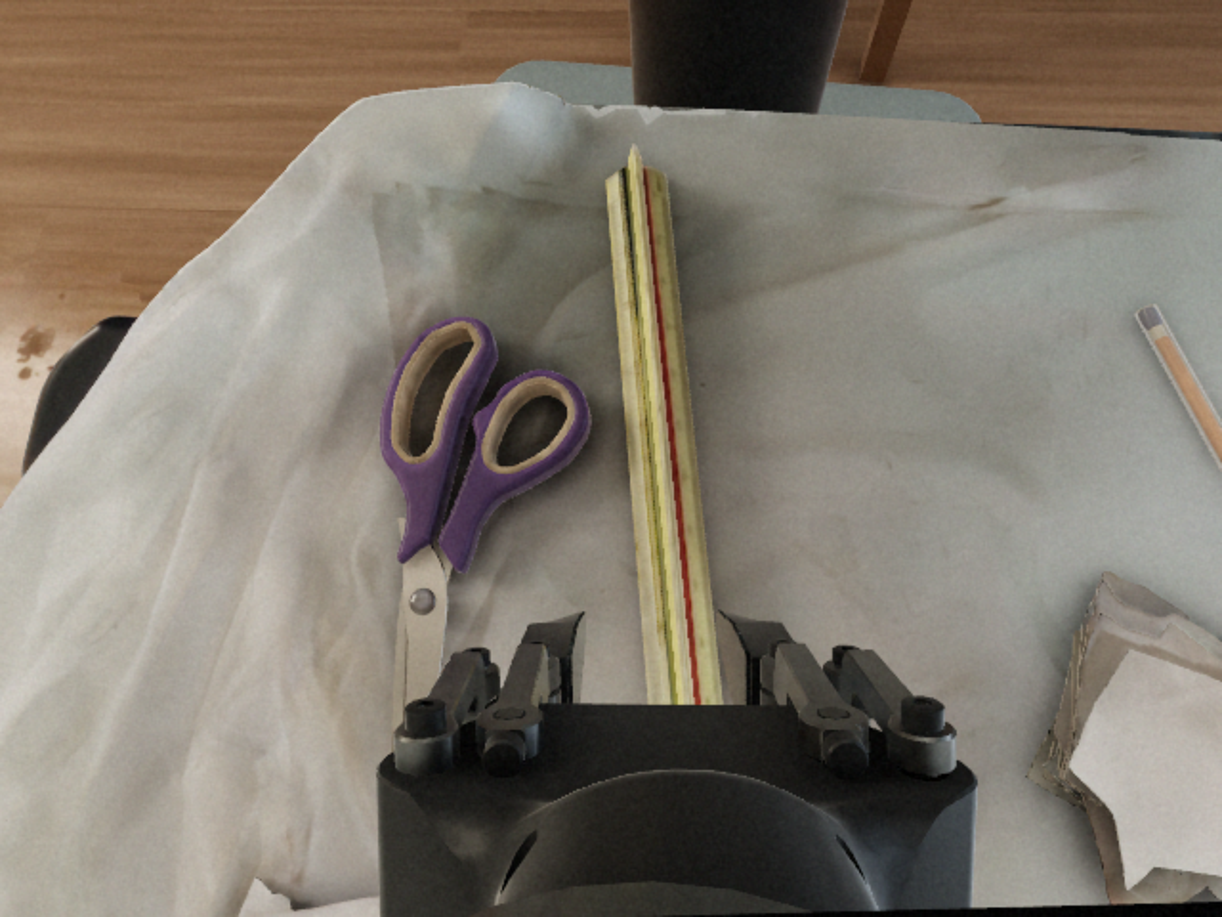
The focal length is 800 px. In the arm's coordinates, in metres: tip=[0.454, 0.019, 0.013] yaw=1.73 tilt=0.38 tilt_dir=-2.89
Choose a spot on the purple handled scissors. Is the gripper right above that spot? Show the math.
Purple handled scissors: at (415, 635)
Where the gripper would land: (652, 632)
Error right in the image ≈ -0.083 m
Error up in the image ≈ 0.000 m
Image right, in the arm's axes = (cos(yaw), sin(yaw)) = (cos(1.73), sin(1.73)) = (-0.159, 0.987)
Image up, in the arm's axes = (-sin(yaw), cos(yaw)) = (-0.987, -0.159)
Move = error right · image right + error up · image up = -0.083 · (-0.159, 0.987) + 0.000 · (-0.987, -0.159) = (0.013, -0.082) m
Target = tip + move = (0.454, 0.019) + (0.013, -0.082) = (0.467, -0.063) m
Length of the move = √(0.013² + (-0.082)²) = 0.083 m
Lined up (within 0.02 m)? 0.083 ≥ 0.02, so no
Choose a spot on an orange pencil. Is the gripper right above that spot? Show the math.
Orange pencil: at (1200, 407)
Where the gripper would land: (652, 632)
Error right in the image ≈ 0.199 m
Error up in the image ≈ 0.075 m
Image right, in the arm's axes = (cos(yaw), sin(yaw)) = (cos(1.73), sin(1.73)) = (-0.159, 0.987)
Image up, in the arm's axes = (-sin(yaw), cos(yaw)) = (-0.987, -0.159)
Move = error right · image right + error up · image up = 0.199 · (-0.159, 0.987) + 0.075 · (-0.987, -0.159) = (-0.106, 0.184) m
Target = tip + move = (0.454, 0.019) + (-0.106, 0.184) = (0.348, 0.203) m
Length of the move = √((-0.106)² + 0.184²) = 0.212 m
Lined up (within 0.02 m)? 0.212 ≥ 0.02, so no
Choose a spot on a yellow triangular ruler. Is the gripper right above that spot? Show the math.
Yellow triangular ruler: at (636, 220)
Where the gripper would land: (652, 632)
Error right in the image ≈ -0.001 m
Error up in the image ≈ 0.156 m
Image right, in the arm's axes = (cos(yaw), sin(yaw)) = (cos(1.73), sin(1.73)) = (-0.159, 0.987)
Image up, in the arm's axes = (-sin(yaw), cos(yaw)) = (-0.987, -0.159)
Move = error right · image right + error up · image up = -0.001 · (-0.159, 0.987) + 0.156 · (-0.987, -0.159) = (-0.154, -0.026) m
Target = tip + move = (0.454, 0.019) + (-0.154, -0.026) = (0.300, -0.007) m
Length of the move = √((-0.154)² + (-0.026)²) = 0.156 m
Lined up (within 0.02 m)? 0.156 ≥ 0.02, so no
